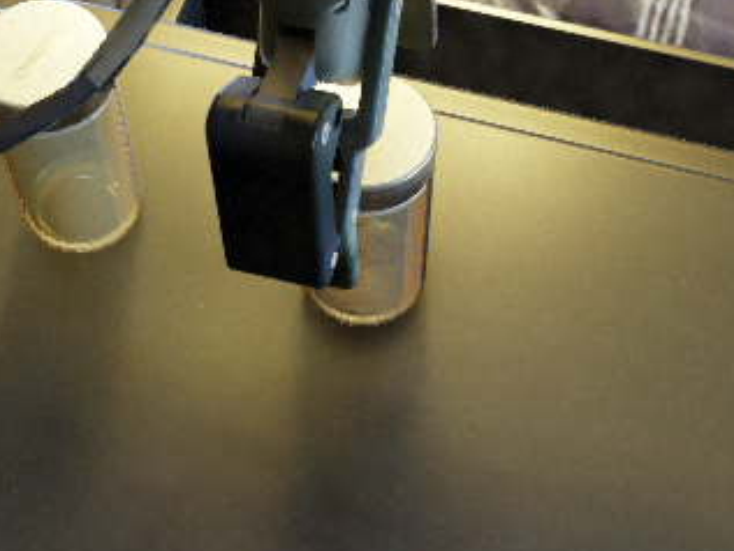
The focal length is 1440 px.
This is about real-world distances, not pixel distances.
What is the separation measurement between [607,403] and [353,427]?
86 mm

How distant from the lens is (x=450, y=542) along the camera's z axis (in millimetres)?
464

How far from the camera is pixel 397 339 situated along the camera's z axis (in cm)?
49.9

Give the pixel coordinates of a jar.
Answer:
[79,202]

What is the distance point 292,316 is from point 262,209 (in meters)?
0.162

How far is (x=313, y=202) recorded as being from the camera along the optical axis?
1.106ft

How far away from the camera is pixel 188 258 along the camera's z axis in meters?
0.515

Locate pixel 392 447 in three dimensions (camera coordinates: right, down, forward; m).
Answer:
(0.008, 0.057, 0.480)

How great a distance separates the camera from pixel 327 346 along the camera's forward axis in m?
0.498

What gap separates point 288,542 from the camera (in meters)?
0.463

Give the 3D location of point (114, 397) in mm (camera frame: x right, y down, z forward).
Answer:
(-85, 41, 487)

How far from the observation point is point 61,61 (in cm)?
44.3

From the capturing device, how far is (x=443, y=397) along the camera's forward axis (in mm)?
489

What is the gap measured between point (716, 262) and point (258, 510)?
18.4cm
